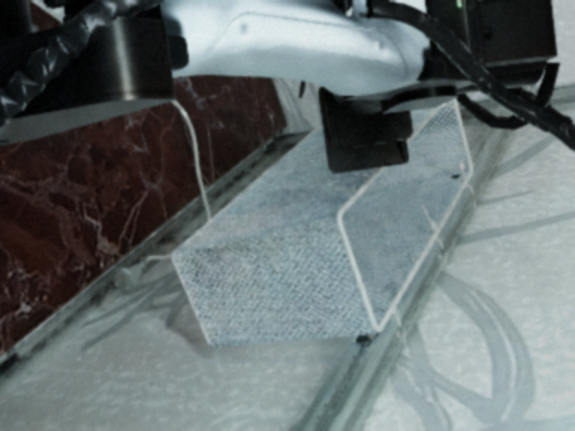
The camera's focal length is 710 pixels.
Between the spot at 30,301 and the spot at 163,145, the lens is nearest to the spot at 30,301.
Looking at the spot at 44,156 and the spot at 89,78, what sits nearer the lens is the spot at 89,78.
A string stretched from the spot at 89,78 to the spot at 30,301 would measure 56.2 cm.
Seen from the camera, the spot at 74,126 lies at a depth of 26.5 cm.
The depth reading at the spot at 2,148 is 70.8 cm.
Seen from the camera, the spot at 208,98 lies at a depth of 101.6 cm.
